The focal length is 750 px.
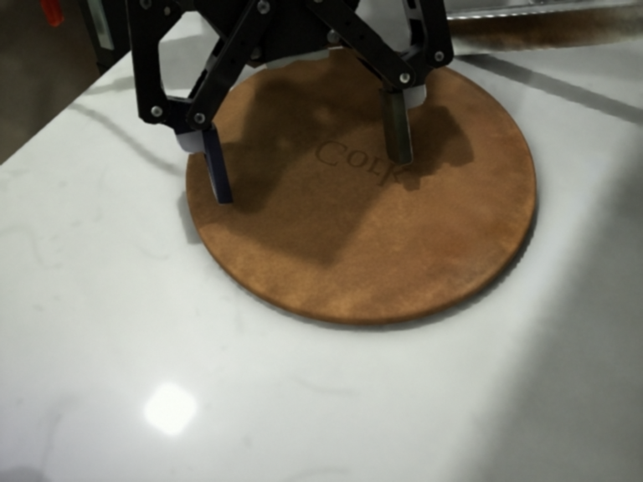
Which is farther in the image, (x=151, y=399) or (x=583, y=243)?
(x=583, y=243)

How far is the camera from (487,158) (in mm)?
398

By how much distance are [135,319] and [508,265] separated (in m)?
0.18

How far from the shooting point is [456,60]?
1.491 ft

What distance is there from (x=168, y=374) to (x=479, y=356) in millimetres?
142

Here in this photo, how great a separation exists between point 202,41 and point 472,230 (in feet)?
0.70

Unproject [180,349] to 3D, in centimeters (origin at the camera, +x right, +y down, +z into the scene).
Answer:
(-6.5, 5.0, 34.6)

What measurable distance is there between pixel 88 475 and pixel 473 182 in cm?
23.1

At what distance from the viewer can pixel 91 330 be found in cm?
35.1

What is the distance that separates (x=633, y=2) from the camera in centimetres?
38.0

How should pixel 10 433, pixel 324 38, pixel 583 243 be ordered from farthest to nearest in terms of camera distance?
1. pixel 583 243
2. pixel 324 38
3. pixel 10 433

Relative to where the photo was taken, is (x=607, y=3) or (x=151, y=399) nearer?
(x=151, y=399)

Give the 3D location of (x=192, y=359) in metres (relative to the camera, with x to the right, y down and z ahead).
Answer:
(-0.059, 0.054, 0.343)

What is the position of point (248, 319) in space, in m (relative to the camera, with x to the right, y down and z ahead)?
(-0.035, 0.037, 0.354)

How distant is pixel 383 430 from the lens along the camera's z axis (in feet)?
1.06

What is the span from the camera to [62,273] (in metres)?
0.37

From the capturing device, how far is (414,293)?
1.154ft

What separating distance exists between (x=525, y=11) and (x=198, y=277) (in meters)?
0.23

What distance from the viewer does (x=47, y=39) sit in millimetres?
1867

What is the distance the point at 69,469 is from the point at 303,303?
0.12 meters

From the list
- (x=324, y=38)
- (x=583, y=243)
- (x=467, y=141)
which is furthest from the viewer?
(x=467, y=141)

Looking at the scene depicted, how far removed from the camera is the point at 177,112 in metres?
0.34

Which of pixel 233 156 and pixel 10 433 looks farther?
pixel 233 156
